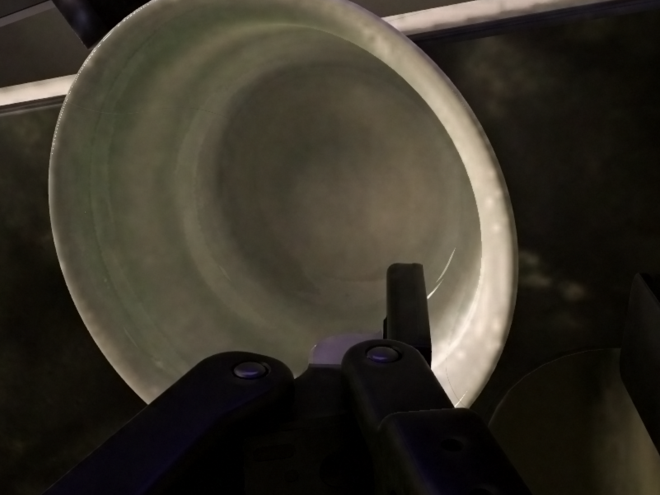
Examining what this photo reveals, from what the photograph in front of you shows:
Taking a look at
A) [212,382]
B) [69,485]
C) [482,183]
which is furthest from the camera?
[482,183]

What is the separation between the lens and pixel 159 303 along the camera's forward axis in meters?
0.24

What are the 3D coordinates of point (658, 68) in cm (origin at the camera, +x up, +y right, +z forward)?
(4.2, 7.6, 20.1)

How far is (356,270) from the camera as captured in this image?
24.2 cm

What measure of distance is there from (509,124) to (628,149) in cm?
2.9

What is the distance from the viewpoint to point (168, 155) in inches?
9.51

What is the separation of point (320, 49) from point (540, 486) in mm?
188

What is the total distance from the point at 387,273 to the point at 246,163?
0.10 metres

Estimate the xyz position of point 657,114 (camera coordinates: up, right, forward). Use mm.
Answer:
(31, 77, 204)

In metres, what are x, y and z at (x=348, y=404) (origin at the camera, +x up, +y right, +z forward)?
(-0.022, 0.003, 0.122)

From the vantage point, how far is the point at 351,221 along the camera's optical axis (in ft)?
0.78

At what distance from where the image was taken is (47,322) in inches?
12.01

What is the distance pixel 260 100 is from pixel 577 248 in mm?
93

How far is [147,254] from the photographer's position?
0.789ft

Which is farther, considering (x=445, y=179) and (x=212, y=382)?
(x=445, y=179)

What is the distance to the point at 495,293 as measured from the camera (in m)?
0.18

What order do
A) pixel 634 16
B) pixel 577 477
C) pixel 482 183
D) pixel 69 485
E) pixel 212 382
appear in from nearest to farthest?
1. pixel 69 485
2. pixel 212 382
3. pixel 482 183
4. pixel 634 16
5. pixel 577 477

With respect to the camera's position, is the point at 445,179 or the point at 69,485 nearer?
the point at 69,485

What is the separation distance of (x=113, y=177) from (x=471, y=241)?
0.09 meters

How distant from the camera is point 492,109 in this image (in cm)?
21.9

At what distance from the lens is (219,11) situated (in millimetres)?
190

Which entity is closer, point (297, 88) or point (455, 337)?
point (455, 337)

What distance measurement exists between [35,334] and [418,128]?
6.45 inches
